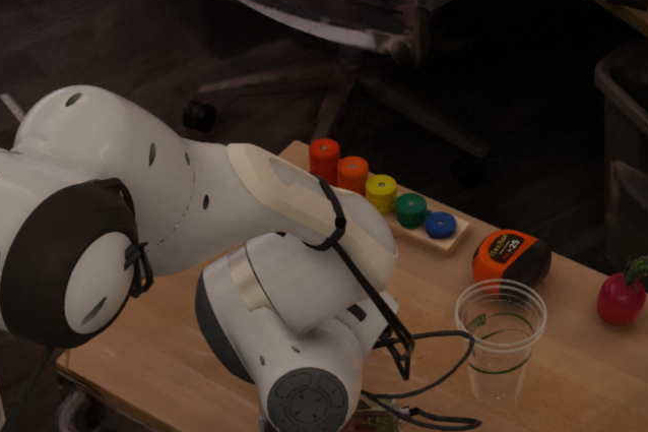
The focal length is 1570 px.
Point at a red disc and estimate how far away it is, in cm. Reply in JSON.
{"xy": [332, 145], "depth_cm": 189.8}
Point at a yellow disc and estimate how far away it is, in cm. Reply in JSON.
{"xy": [387, 190], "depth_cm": 186.7}
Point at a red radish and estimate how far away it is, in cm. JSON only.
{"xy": [618, 302], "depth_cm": 172.0}
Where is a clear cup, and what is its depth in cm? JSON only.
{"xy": [522, 312], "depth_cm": 165.0}
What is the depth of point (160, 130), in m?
1.122
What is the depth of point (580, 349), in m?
1.729
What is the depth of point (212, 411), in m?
1.668
